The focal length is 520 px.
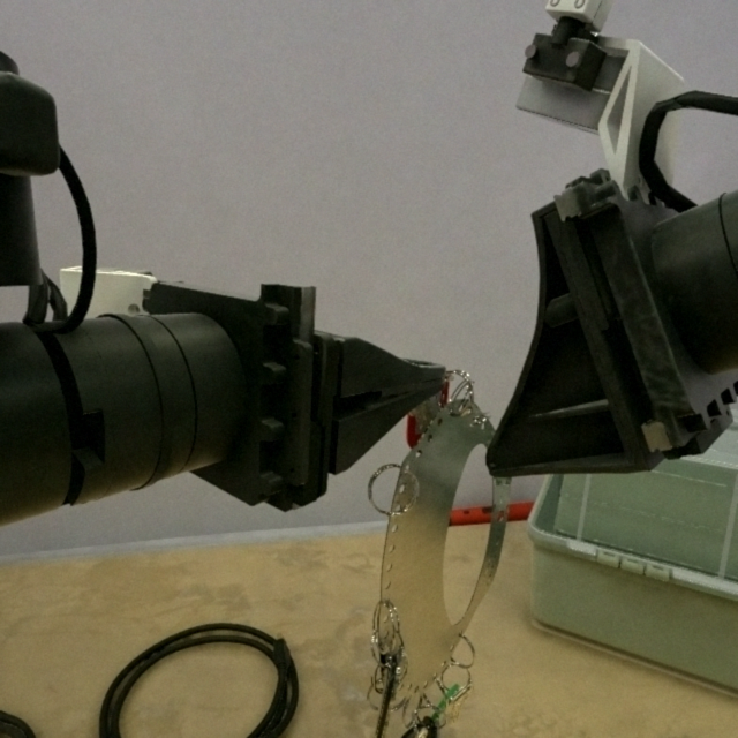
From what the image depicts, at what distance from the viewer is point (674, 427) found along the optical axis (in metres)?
0.161

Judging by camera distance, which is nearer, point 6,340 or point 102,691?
point 6,340

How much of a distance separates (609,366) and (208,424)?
0.136 meters

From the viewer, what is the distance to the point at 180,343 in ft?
0.552

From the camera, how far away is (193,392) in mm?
165

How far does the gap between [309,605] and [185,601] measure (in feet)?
0.431

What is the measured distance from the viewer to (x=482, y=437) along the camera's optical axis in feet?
0.938

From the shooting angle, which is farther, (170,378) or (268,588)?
(268,588)

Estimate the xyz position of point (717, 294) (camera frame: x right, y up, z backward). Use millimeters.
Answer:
(103, 22, -155)

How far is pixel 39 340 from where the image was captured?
5.54 inches

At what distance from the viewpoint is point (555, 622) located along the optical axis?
1.687 ft

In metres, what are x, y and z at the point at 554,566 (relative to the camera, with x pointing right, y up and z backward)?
(0.178, -0.190, -0.501)

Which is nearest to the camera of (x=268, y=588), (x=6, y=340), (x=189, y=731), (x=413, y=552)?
(x=6, y=340)

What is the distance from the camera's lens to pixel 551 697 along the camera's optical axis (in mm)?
451

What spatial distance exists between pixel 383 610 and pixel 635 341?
16.8cm

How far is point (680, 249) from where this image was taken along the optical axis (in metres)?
0.163

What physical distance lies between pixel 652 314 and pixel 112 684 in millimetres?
499
